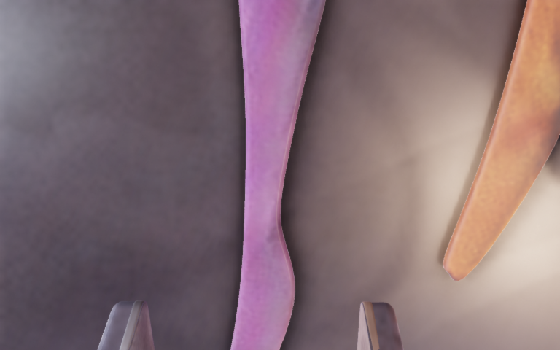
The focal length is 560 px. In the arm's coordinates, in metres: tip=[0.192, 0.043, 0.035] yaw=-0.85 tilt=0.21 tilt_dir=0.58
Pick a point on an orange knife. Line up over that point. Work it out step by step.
Orange knife: at (538, 113)
Spot straight below the gripper: (258, 205)
Error right in the picture ≈ 0.092 m
Error up in the picture ≈ 0.030 m
Picture right, in the arm's axes = (cos(yaw), sin(yaw)) = (cos(-0.85), sin(-0.85)) = (0.660, -0.751)
Picture up, in the arm's axes = (-sin(yaw), cos(yaw)) = (0.751, 0.660)
Move = error right · picture right + error up · picture up = 0.092 · (0.660, -0.751) + 0.030 · (0.751, 0.660) = (0.083, -0.049) m
Target = tip + move = (0.192, 0.043) + (0.083, -0.049) = (0.275, -0.006) m
Length of the move = √(0.083² + (-0.049)²) = 0.096 m
Already lined up (within 0.02 m)? 0.096 ≥ 0.02, so no
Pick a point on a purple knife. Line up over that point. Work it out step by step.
Purple knife: at (267, 83)
Spot straight below the gripper: (258, 205)
Error right in the picture ≈ 0.004 m
Error up in the picture ≈ 0.041 m
Picture right, in the arm's axes = (cos(yaw), sin(yaw)) = (cos(-0.85), sin(-0.85)) = (0.660, -0.751)
Picture up, in the arm's axes = (-sin(yaw), cos(yaw)) = (0.751, 0.660)
Move = error right · picture right + error up · picture up = 0.004 · (0.660, -0.751) + 0.041 · (0.751, 0.660) = (0.033, 0.024) m
Target = tip + move = (0.192, 0.043) + (0.033, 0.024) = (0.225, 0.067) m
Length of the move = √(0.033² + 0.024²) = 0.041 m
Already lined up (within 0.02 m)? 0.041 ≥ 0.02, so no
